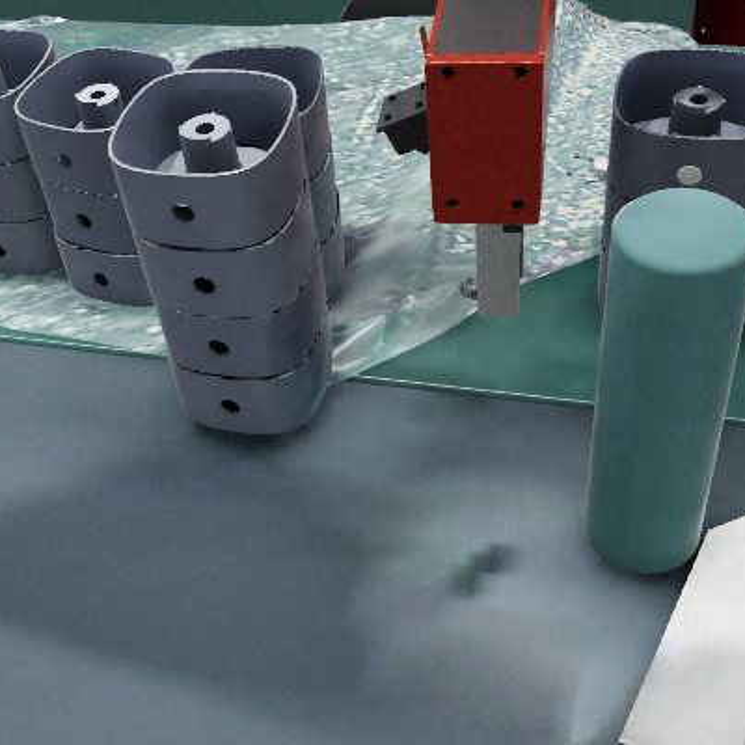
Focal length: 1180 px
**How far does the camera sit from the teal cylinder? Answer in a sentence.**
It's about 44.4 cm away.

**Would a 2.7 cm slot accommodate the teal cylinder widthwise? Answer yes or no.**
No.

